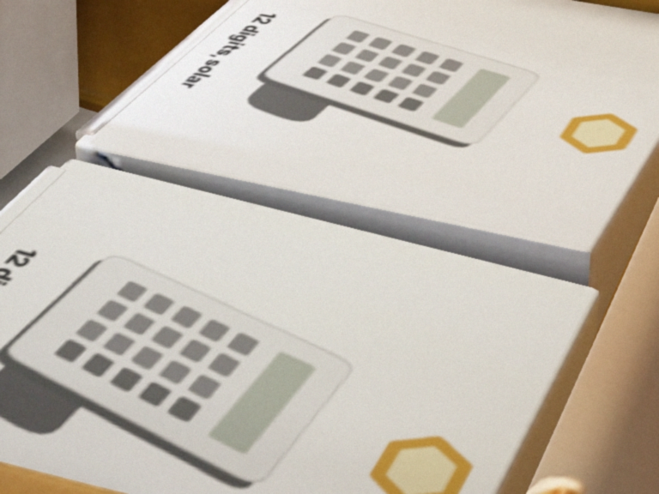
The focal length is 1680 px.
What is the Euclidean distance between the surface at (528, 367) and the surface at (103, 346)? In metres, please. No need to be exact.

Straight line: 0.09 m.

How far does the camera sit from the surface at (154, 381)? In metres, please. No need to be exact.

Estimated at 0.36 m.

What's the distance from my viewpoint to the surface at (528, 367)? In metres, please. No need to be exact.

The depth is 0.36 m.

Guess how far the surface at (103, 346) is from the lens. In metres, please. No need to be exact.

I'd estimate 0.37 m.

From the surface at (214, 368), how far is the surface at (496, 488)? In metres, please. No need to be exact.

0.07 m or so.

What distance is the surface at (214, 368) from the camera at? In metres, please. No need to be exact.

It's roughly 0.36 m from the lens.

